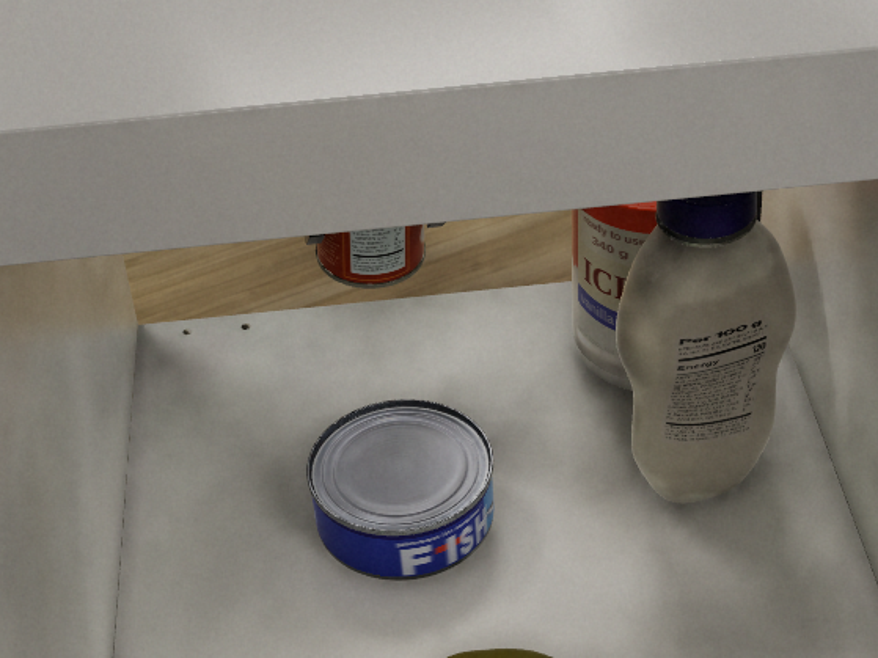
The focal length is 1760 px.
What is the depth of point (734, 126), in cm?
42.0
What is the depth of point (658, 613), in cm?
76.2
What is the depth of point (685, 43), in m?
0.416
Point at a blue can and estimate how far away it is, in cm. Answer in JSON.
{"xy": [421, 454], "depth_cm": 80.2}
